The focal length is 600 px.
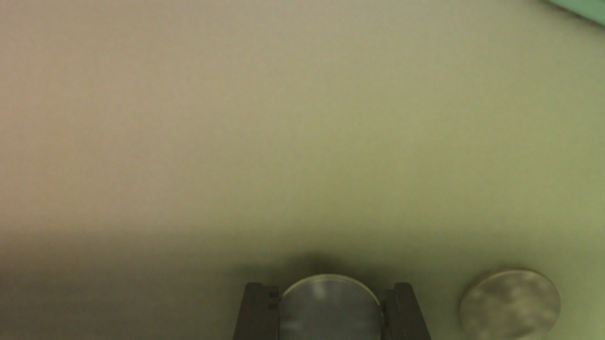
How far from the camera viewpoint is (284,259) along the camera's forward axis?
142 mm

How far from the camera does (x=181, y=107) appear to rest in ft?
0.416

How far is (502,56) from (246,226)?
0.067 meters

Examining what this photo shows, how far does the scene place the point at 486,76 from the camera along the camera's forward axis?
0.123 m

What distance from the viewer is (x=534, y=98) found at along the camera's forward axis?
0.125 metres

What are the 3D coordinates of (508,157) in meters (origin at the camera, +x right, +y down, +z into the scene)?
(0.045, -0.003, 0.131)

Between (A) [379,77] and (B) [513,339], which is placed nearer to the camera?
(A) [379,77]

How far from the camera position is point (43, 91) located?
0.126 meters

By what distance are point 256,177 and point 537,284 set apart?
0.235 feet

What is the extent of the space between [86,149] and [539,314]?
0.114m

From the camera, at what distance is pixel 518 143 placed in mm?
130

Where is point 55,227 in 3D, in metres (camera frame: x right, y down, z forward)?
(-0.058, 0.013, 0.139)

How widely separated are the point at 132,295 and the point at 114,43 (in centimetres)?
6.2

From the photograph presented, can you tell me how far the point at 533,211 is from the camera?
0.136m

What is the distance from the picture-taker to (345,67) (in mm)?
123

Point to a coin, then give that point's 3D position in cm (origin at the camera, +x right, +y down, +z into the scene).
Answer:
(494, 315), at (4.7, 3.6, 14.6)

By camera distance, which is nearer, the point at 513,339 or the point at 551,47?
the point at 551,47
